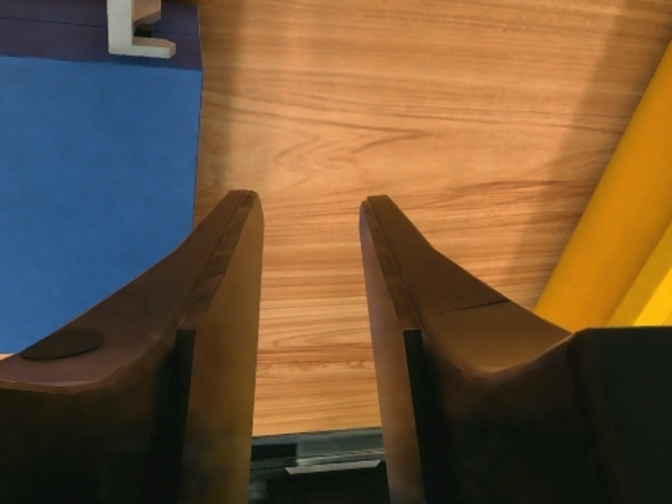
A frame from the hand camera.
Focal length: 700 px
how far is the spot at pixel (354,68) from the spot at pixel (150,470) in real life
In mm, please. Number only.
171
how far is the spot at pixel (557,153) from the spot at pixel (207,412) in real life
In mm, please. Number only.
207
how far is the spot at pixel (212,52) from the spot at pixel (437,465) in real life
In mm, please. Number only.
163
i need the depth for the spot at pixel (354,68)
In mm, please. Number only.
218
